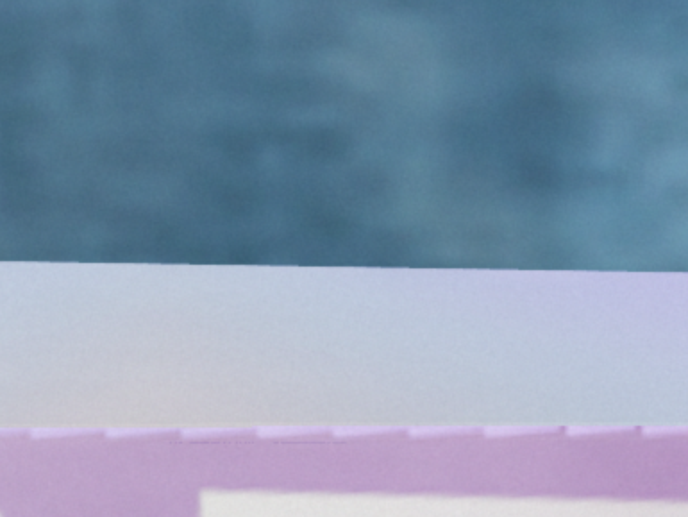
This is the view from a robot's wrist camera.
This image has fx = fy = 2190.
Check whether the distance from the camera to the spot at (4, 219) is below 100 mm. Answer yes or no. No.
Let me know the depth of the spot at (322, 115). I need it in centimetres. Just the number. 21.3
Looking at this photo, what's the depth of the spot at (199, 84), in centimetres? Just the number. 21.2
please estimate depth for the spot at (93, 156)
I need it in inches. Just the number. 8.4
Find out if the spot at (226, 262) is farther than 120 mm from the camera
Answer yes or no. Yes.
